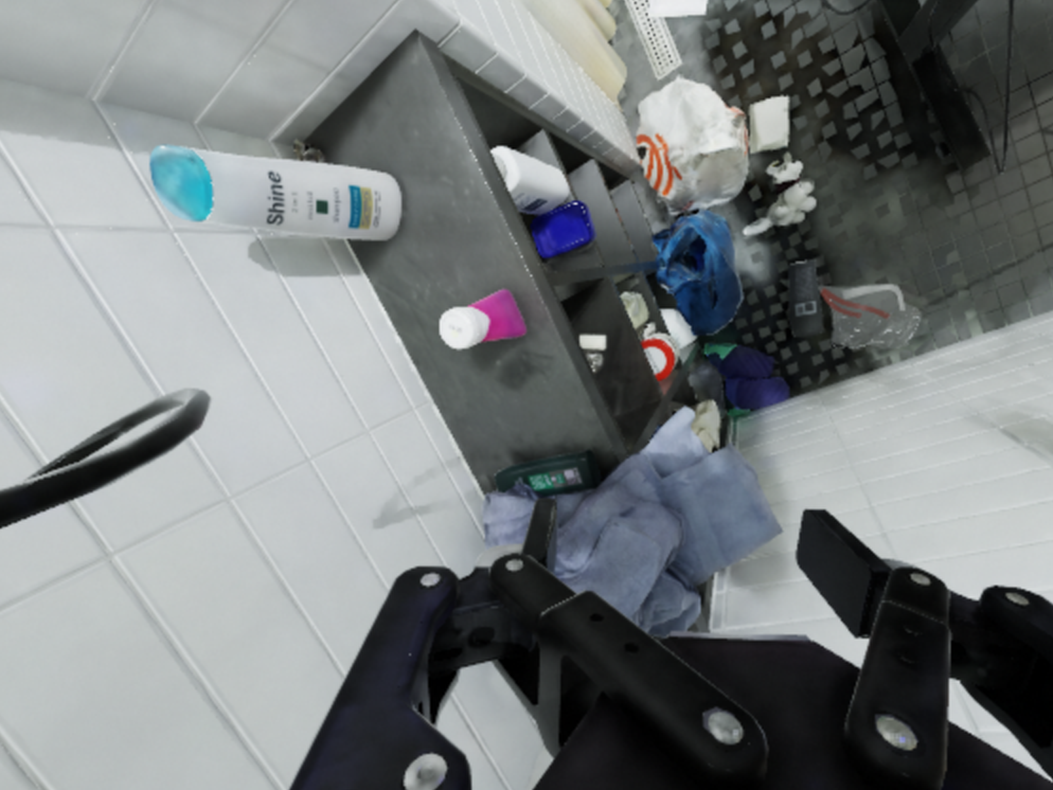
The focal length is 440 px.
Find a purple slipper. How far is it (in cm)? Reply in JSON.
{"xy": [773, 385], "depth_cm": 129.2}
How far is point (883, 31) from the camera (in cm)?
99.6
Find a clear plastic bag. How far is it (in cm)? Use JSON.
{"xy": [868, 305], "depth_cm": 108.9}
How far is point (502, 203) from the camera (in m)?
0.481
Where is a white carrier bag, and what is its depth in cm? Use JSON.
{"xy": [682, 127], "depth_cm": 99.3}
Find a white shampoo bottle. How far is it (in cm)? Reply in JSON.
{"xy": [243, 199], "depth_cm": 35.6}
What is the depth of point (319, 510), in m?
0.415
